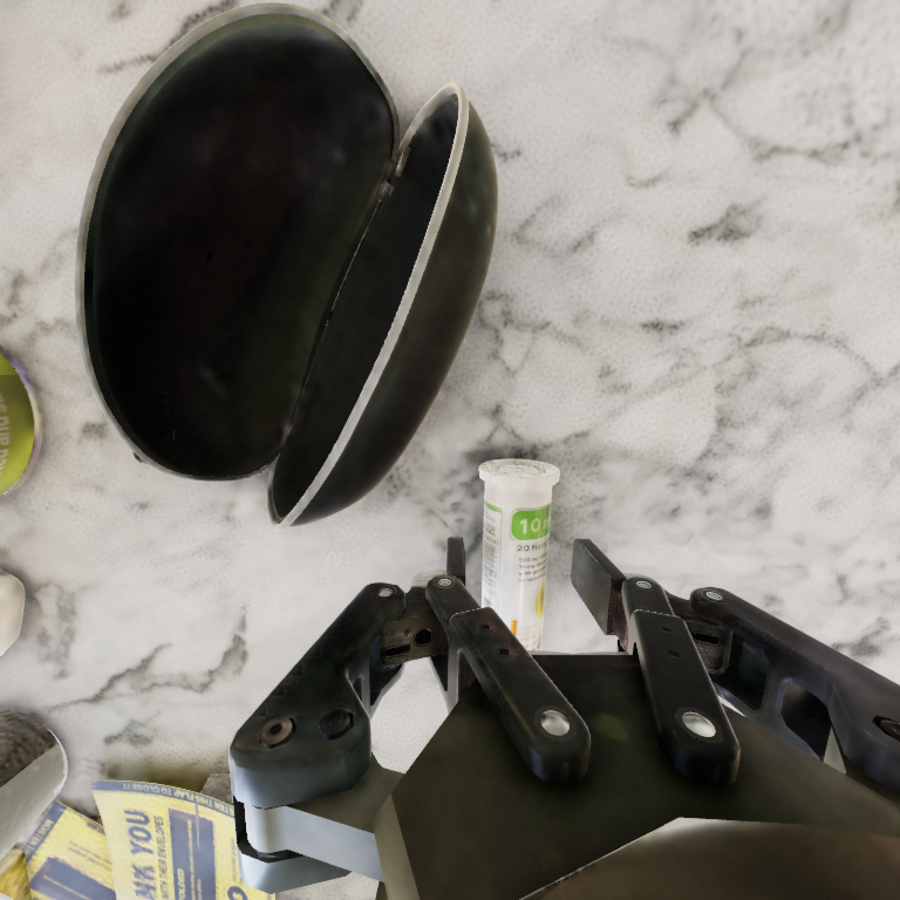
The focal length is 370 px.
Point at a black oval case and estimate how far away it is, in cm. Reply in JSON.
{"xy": [218, 348], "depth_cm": 15.6}
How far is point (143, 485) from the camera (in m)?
0.174
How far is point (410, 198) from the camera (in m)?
0.149
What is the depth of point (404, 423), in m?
0.114
